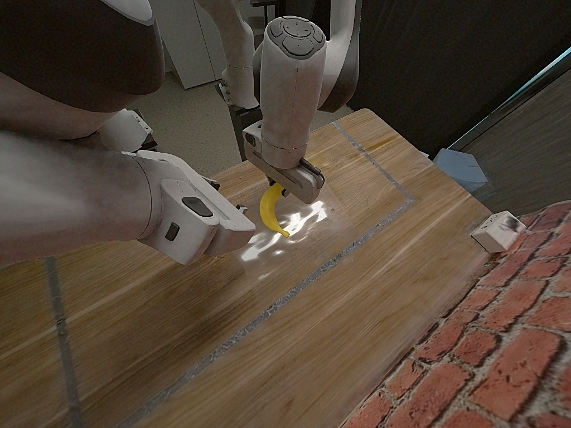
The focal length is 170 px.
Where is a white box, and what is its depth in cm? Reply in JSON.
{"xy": [499, 228], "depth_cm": 52.7}
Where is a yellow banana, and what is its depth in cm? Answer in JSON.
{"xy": [267, 202], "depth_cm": 40.1}
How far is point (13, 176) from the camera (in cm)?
9.2
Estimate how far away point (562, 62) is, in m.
0.911
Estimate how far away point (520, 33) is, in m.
0.985
